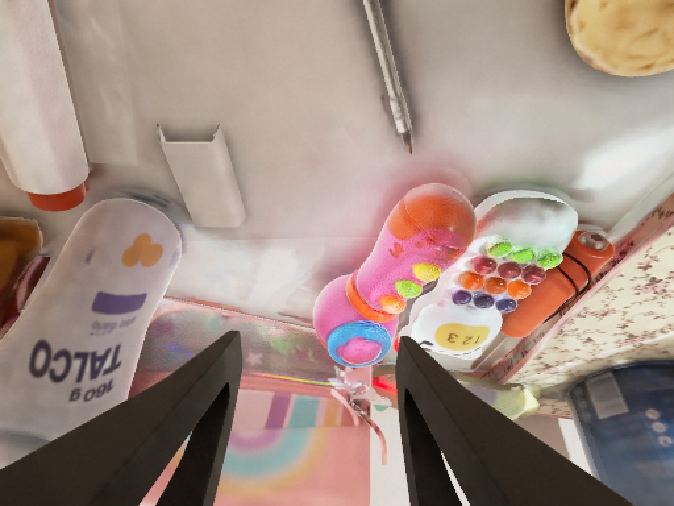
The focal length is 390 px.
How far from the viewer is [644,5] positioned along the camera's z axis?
0.150 meters

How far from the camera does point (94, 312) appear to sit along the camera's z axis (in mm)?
195

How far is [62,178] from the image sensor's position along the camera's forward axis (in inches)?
8.24

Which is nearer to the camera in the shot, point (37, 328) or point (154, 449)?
point (154, 449)

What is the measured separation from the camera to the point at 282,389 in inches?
12.19

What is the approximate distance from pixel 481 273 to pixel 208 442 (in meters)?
0.193

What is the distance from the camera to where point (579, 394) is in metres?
0.384

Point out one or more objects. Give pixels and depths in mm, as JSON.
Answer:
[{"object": "pink toy microphone", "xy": [404, 245], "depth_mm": 217}, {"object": "white rectangular cover", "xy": [212, 207], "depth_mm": 246}, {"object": "thin metallic rod", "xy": [406, 128], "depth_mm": 199}]

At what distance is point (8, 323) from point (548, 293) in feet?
1.254

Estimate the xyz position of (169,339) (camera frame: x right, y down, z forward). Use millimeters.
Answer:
(-130, 67, 305)

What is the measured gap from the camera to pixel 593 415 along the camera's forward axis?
1.194 feet

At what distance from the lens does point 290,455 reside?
281 millimetres

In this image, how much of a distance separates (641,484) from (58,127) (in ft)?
1.526

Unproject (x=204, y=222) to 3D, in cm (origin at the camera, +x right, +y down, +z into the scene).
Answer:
(-8.6, -2.0, 25.6)

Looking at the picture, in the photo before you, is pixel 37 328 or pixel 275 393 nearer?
pixel 37 328

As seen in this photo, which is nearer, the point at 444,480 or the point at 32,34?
the point at 444,480

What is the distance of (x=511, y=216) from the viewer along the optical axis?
8.72 inches

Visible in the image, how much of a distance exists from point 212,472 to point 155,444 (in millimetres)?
37
